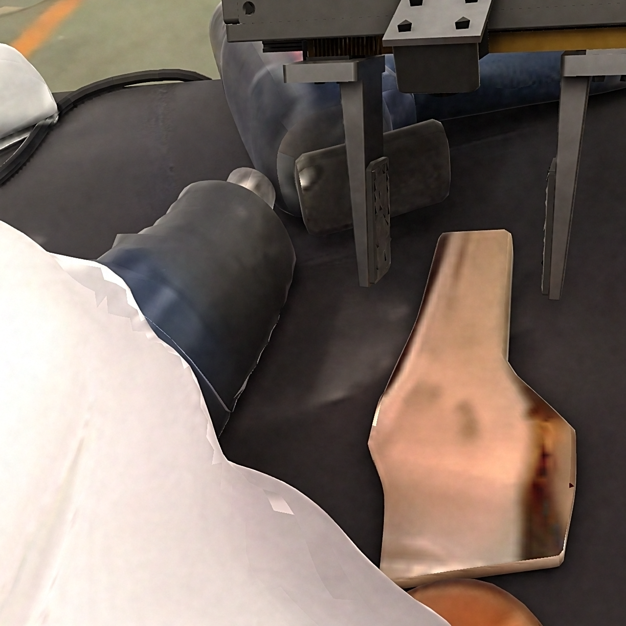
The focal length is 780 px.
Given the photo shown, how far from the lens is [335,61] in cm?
26.6

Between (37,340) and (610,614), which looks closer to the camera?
(37,340)

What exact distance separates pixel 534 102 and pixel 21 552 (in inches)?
12.68

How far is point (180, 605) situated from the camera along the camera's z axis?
0.107m

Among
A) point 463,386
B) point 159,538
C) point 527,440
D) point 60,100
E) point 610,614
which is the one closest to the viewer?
point 159,538

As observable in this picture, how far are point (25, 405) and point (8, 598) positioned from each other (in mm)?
42

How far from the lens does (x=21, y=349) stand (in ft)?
0.632

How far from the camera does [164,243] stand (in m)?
0.292

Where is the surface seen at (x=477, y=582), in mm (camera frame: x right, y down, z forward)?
(42, 69, 199)

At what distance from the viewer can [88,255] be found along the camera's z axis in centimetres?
40.5

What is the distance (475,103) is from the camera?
38.3 cm

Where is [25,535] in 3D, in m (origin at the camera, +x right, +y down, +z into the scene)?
(-0.062, 0.048, 0.167)

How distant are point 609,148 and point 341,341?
16.4cm

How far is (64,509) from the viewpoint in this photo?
15.7cm

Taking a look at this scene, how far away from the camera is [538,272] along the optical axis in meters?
0.319

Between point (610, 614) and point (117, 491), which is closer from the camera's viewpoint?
point (117, 491)

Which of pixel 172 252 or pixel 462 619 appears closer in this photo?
pixel 462 619

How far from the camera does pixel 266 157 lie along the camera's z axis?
1.154ft

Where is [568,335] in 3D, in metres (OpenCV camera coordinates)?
(0.095, 0.008, 0.291)

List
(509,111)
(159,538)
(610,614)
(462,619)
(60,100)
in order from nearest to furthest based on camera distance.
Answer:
(159,538), (462,619), (610,614), (509,111), (60,100)

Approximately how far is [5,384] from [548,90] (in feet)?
0.981

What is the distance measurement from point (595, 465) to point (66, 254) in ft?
0.932
